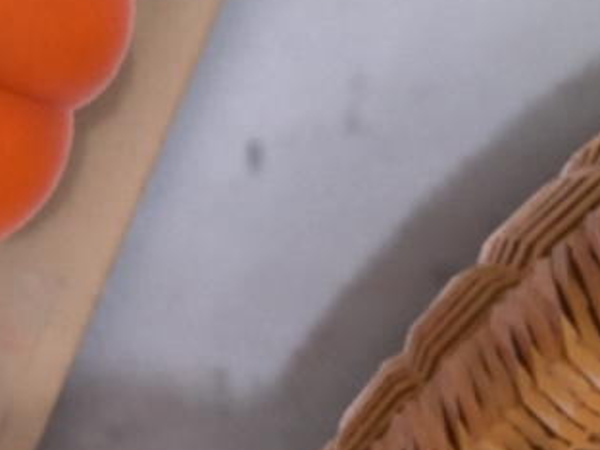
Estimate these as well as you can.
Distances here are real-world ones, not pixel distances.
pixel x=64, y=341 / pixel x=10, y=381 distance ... 1.2 cm
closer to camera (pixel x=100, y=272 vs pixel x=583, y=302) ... pixel x=583, y=302
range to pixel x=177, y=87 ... 15.3 cm
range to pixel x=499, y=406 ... 10.9 cm
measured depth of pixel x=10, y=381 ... 15.6 cm
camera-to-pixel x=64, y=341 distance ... 15.7 cm
